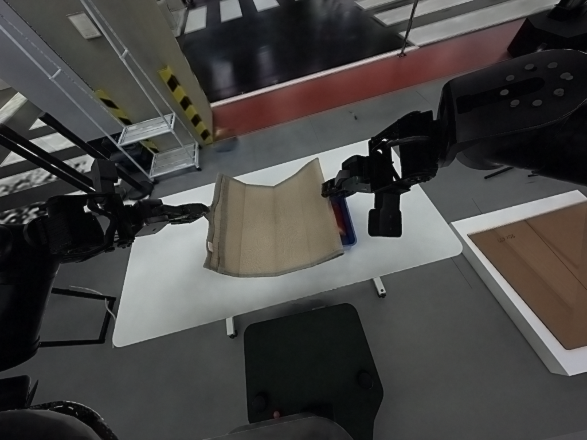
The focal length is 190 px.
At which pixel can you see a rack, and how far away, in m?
(185,149), 1.985 m

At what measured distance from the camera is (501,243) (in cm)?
123.7

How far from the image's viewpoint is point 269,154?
2146mm

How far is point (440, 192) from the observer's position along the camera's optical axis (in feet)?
5.223

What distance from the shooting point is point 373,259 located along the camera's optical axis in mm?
648

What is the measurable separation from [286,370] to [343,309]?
1.285ft

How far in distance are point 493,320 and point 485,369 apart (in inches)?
10.81

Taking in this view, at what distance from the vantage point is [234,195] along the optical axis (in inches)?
25.01

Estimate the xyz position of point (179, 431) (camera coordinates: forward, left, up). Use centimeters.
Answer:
(111.6, 65.4, -121.4)

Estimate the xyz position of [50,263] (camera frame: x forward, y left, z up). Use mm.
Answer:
(337, 421, -75)

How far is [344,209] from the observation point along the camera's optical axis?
70.0 cm

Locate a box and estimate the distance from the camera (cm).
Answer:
(550, 350), 97.1 cm

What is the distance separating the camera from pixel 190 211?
1.542 feet

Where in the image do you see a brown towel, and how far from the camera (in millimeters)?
[286, 228], 602 millimeters

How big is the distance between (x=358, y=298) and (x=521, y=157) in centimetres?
125.5

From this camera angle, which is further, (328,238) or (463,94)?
(328,238)

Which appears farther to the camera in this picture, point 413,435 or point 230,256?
point 413,435

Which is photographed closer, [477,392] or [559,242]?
[477,392]

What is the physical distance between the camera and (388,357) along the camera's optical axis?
1131 mm

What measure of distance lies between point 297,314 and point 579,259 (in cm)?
166.6
